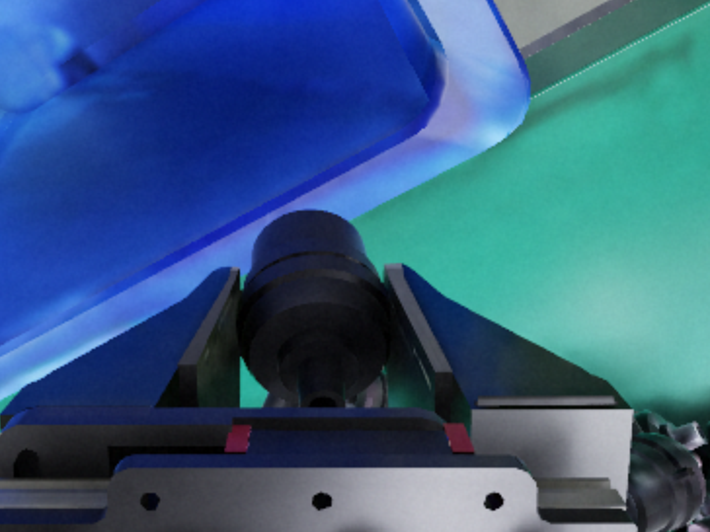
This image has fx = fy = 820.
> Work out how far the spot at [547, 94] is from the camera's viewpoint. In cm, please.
27.1 centimetres
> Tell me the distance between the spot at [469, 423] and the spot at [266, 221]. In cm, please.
16.4 centimetres
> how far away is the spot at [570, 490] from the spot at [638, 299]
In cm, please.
22.7 centimetres
